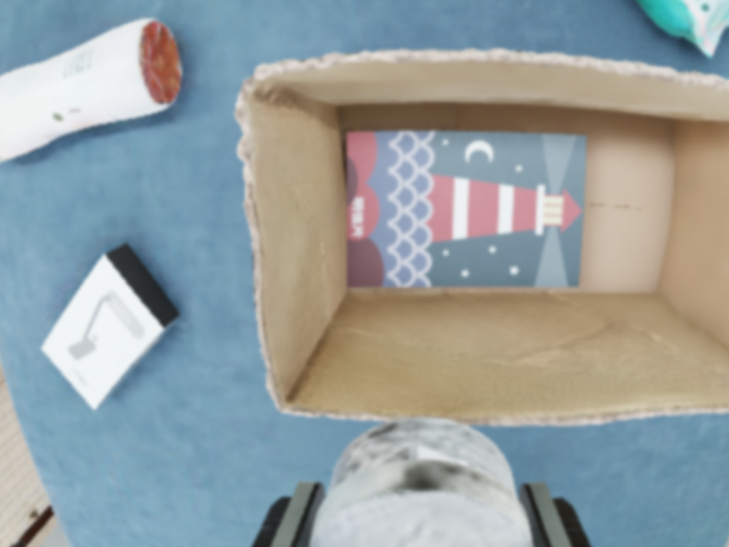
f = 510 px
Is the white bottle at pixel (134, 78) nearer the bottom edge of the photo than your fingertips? No
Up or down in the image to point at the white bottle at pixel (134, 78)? Up
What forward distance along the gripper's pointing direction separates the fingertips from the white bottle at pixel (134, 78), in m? 0.146 meters
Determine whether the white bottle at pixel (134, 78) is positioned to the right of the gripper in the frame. No
